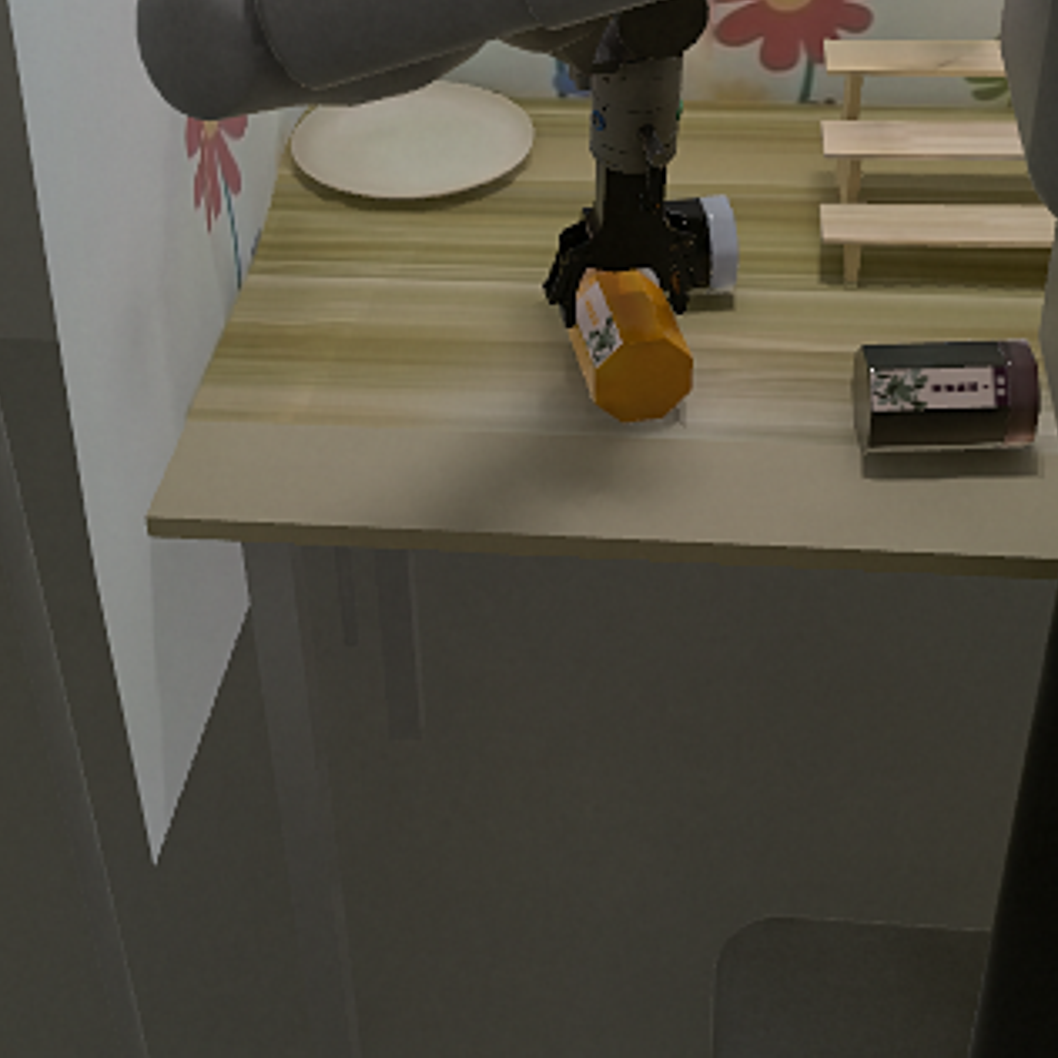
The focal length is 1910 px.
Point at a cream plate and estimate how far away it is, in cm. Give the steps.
Pixel: (450, 152)
Opposite edges: (301, 170), (528, 118)
Apparent size = sqrt((528 - 301)**2 + (170 - 118)**2) = 233 px
Real size ~ 21.2 cm
Depth = focal length * real size / apparent size = 1910 * 21.2 / 233 = 173.8 cm
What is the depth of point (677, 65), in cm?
119.2
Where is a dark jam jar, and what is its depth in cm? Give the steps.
Pixel: (972, 380)
Opposite edges: (850, 396), (1010, 396)
Apparent size = 1010 - 850 = 160 px
Real size ~ 10.6 cm
Depth = focal length * real size / apparent size = 1910 * 10.6 / 160 = 126.5 cm
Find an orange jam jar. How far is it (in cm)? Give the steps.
Pixel: (621, 323)
Opposite edges: (579, 363), (679, 326)
Apparent size = sqrt((679 - 579)**2 + (363 - 326)**2) = 107 px
Real size ~ 7.5 cm
Depth = focal length * real size / apparent size = 1910 * 7.5 / 107 = 133.9 cm
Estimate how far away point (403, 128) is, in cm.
170.8
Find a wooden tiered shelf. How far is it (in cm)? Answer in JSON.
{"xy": [989, 135], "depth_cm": 148.3}
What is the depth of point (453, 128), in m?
1.703
